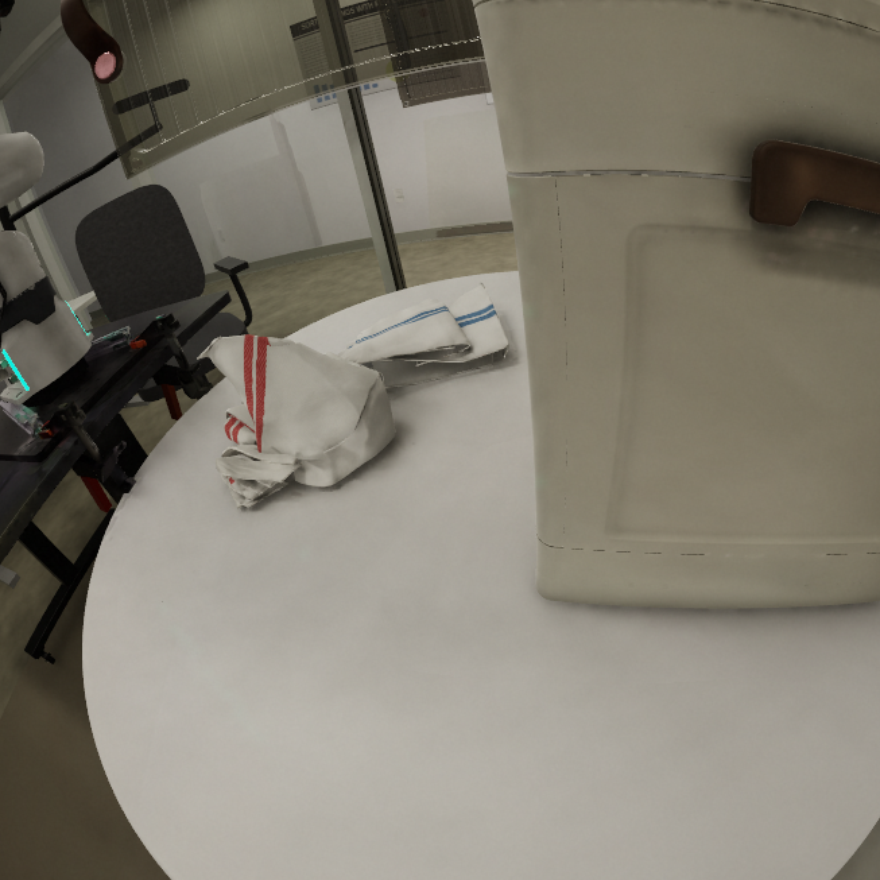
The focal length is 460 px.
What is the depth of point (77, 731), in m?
0.887
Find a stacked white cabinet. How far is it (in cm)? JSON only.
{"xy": [747, 454], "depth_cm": 17.7}
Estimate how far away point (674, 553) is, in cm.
23.2
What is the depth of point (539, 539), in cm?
26.3
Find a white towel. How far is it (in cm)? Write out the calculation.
Pixel: (344, 400)
Edges: (282, 339), (313, 486)
Size in pixels = √((313 - 282)² + (486 - 339)²) = 150 px
Real size ≈ 14.2 cm
Distance = focal length × real size / size in pixels = 460 × 14.2 / 150 = 43.5 cm
